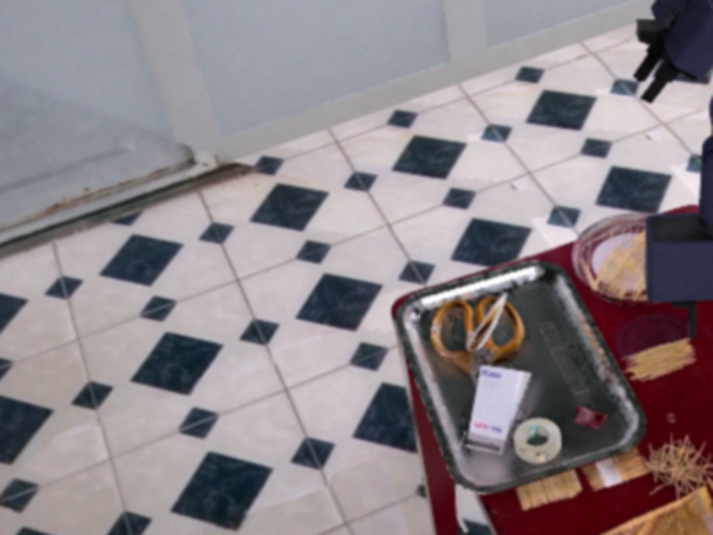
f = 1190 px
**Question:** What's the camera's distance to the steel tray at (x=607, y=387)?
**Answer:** Roughly 1.29 m.

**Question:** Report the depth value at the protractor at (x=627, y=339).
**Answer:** It's about 1.33 m away.

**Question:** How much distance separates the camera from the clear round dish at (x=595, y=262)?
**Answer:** About 1.43 m.

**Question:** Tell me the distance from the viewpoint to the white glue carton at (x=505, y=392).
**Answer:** It's about 1.29 m away.

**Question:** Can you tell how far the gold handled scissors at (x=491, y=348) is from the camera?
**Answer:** 1.34 m, roughly.

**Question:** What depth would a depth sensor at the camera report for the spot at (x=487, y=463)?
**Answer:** Depth: 1.24 m.

